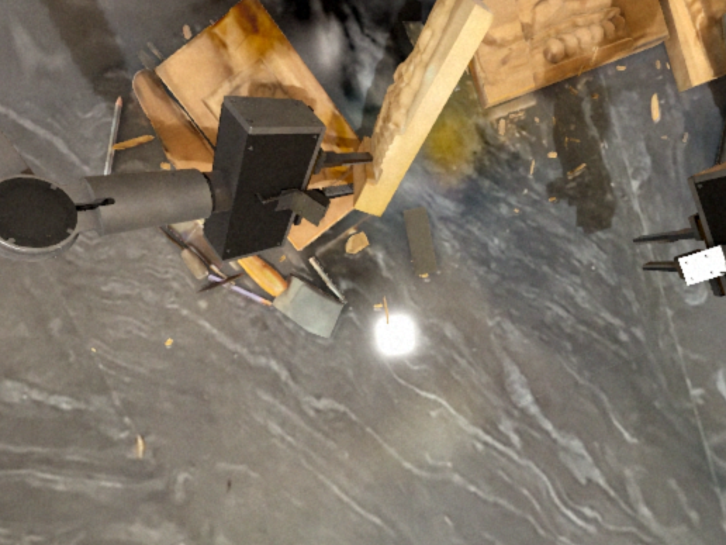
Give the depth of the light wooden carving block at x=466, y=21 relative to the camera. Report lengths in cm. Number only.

32.4

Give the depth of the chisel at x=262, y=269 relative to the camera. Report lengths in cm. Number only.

57.9

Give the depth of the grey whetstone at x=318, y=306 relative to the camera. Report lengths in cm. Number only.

60.2

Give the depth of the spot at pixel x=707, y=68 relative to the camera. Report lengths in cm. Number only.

55.8

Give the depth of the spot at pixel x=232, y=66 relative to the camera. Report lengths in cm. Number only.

54.4

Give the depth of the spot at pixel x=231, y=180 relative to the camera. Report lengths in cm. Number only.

34.5

